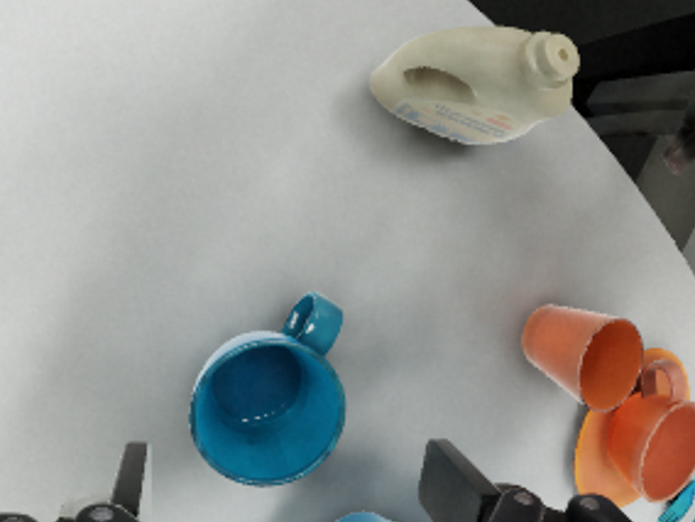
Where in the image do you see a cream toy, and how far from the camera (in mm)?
(500,104), 180 mm

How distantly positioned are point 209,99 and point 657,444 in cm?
31.4

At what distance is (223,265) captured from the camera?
0.733ft

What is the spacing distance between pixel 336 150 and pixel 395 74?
4.5 centimetres

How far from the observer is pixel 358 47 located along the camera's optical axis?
0.755 ft

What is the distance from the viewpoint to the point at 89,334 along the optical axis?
0.210 meters

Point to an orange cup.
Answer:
(669,457)

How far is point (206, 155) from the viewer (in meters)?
0.217

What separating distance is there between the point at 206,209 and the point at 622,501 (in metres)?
0.299

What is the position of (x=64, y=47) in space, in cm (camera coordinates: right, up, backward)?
(-10.9, 9.3, -19.5)

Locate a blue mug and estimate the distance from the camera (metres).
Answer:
(258, 432), 0.226 metres

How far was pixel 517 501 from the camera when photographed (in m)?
0.121

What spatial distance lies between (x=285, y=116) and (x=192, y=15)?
0.058 metres

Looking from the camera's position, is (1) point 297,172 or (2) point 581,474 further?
(2) point 581,474

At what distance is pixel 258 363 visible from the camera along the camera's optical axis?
0.751ft

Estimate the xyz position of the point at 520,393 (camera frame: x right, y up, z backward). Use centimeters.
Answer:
(9.2, -6.4, -27.3)

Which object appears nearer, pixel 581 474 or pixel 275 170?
pixel 275 170

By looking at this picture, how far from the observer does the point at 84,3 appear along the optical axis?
19.5 centimetres

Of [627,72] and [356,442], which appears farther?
[627,72]

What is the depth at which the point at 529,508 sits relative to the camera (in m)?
0.117
